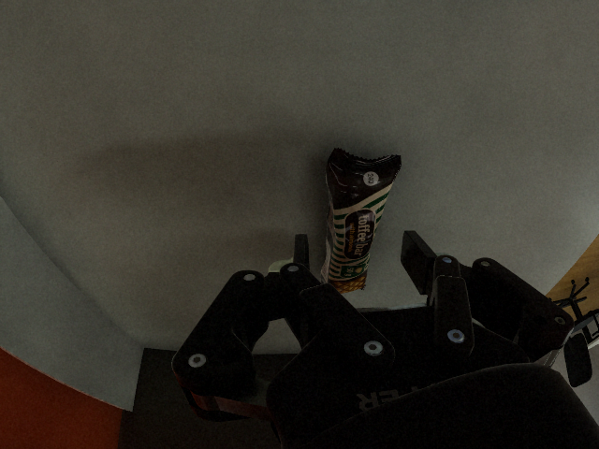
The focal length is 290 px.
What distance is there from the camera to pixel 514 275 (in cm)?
10.2

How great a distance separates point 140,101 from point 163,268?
144 mm

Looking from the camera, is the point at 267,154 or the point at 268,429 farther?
the point at 268,429

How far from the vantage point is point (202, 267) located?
22.0 cm

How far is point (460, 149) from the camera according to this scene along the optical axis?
5.77 inches

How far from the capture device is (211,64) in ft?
0.368

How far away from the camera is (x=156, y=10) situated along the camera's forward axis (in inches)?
3.57

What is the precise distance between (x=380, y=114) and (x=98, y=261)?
248mm

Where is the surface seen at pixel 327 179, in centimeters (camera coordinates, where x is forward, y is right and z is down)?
(14.4, 1.4, -2.3)

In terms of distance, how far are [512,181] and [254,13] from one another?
7.36 inches

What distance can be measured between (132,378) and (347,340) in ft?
1.310

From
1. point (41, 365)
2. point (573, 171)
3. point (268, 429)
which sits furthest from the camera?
point (268, 429)

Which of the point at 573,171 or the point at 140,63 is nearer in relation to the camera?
the point at 140,63

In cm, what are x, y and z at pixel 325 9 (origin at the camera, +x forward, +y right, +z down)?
(9.7, 1.1, -8.8)

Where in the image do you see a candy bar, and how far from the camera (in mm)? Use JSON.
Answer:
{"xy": [350, 232], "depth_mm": 155}

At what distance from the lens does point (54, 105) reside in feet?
0.371

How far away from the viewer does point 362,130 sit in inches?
5.51

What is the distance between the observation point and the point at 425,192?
17.0 cm
